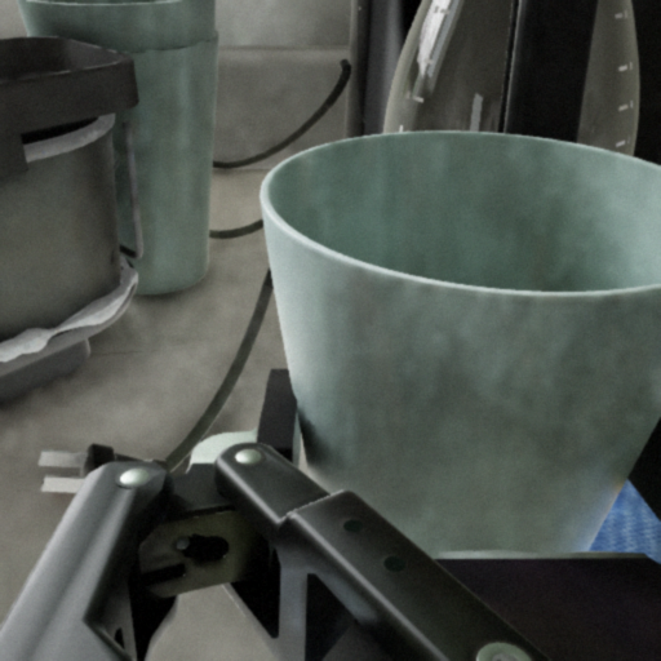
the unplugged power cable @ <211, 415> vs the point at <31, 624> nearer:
The point at <31, 624>.
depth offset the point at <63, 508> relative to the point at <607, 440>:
129 mm.
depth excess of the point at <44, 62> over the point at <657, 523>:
47 mm.
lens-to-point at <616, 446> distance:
118 mm.
